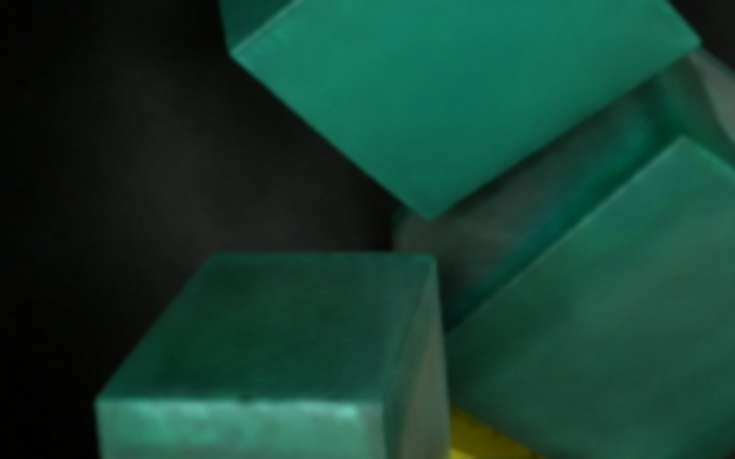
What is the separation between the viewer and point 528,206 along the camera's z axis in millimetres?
129

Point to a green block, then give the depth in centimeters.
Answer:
[538, 16], 11.5 centimeters

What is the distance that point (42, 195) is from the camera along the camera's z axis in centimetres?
13.8

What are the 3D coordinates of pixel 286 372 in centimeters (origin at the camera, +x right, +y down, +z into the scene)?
(-0.6, 1.1, 10.0)

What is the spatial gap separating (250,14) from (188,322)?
29 mm

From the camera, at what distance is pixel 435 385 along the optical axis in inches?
4.68

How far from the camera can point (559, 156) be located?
0.129 m

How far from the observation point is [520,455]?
14.1cm

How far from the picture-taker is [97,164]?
140mm

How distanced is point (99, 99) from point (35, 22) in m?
0.014

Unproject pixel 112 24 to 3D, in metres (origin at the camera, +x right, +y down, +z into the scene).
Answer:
(-0.027, -0.022, 0.129)

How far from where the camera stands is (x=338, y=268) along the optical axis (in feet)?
0.398

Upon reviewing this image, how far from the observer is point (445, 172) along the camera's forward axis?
0.419ft

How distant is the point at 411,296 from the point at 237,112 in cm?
4.1
